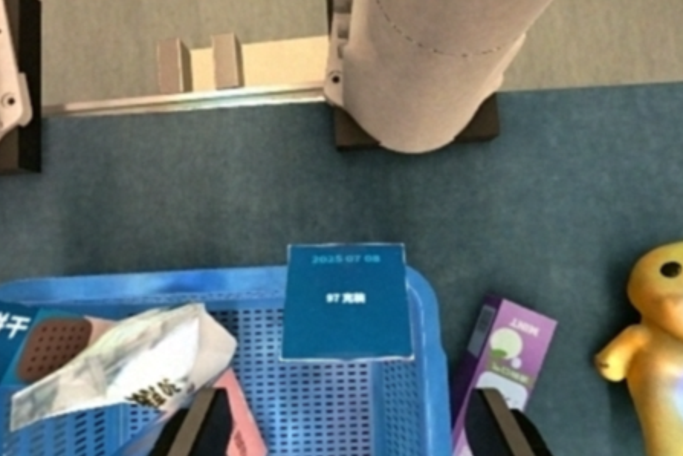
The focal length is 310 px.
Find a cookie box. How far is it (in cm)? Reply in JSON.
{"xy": [362, 289], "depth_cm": 13.1}
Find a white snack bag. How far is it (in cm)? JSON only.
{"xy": [135, 374], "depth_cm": 21.4}
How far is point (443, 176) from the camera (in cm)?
34.0
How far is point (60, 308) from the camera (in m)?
0.270
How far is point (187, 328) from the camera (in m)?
0.227
